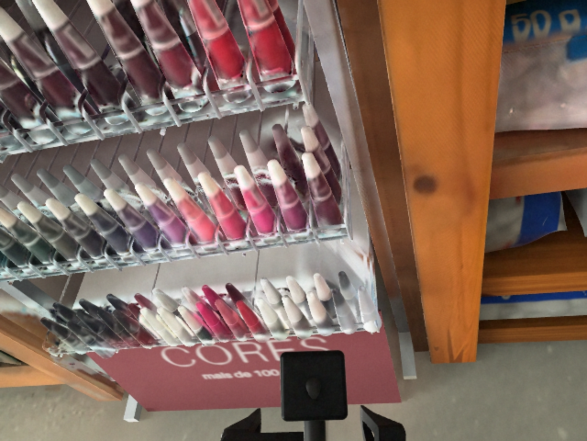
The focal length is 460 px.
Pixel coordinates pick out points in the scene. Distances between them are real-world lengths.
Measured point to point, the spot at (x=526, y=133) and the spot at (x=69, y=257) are 45 cm apart.
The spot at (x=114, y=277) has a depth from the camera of 73 cm.
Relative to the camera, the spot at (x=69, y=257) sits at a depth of 45 cm.
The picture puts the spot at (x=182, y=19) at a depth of 28 cm.
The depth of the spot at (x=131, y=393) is 82 cm.
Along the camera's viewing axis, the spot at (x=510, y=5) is 36 cm out.
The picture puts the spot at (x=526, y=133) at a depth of 42 cm.
